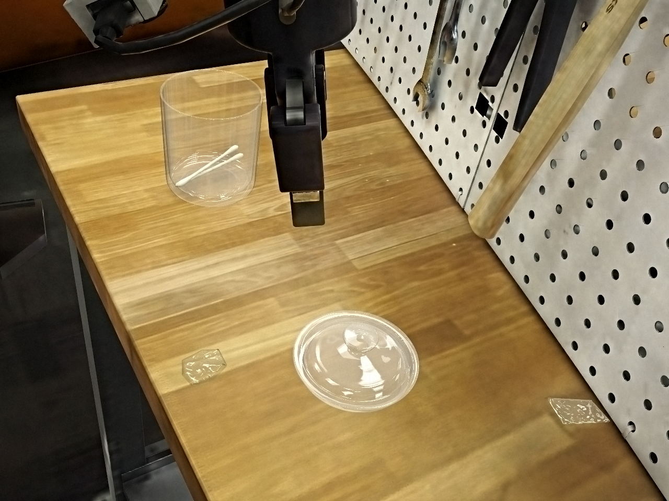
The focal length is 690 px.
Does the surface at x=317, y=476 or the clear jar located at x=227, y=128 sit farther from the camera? The clear jar located at x=227, y=128
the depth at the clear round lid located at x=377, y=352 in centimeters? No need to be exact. Approximately 50 centimetres
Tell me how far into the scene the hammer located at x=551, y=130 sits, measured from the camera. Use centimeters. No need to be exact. Approximately 45 centimetres
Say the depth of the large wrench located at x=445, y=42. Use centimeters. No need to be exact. Approximately 63 centimetres
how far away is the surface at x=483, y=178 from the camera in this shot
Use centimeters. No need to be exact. Approximately 64 centimetres
